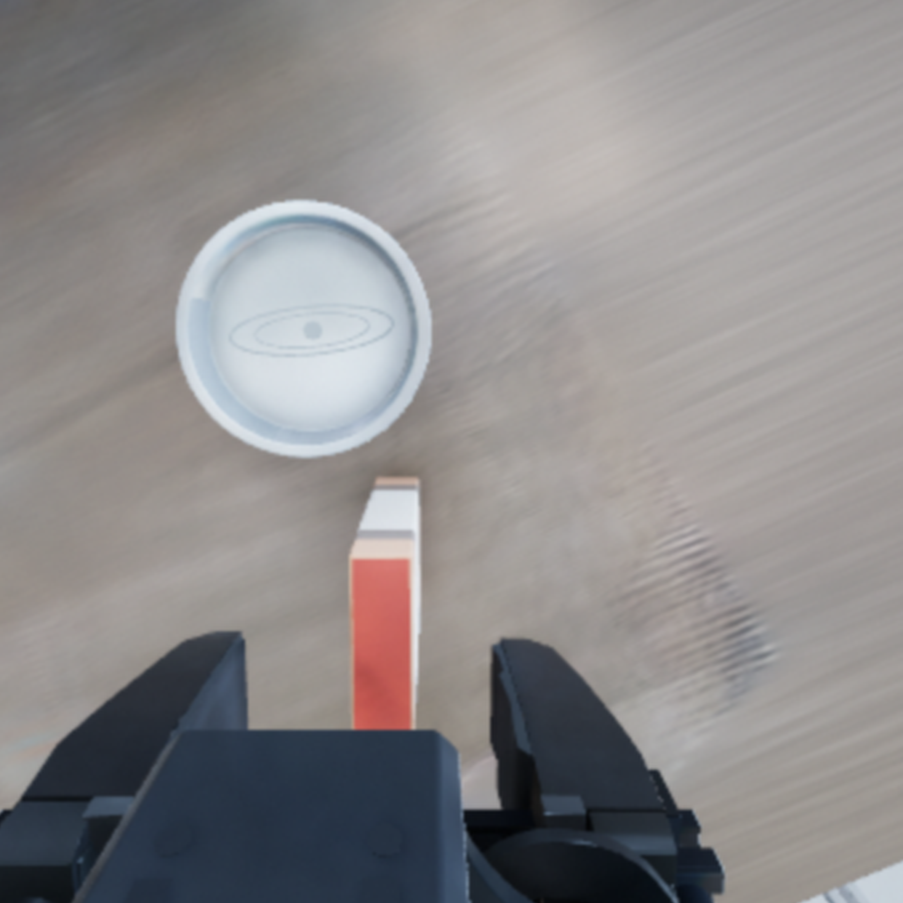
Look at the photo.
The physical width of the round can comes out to 6.3 cm.
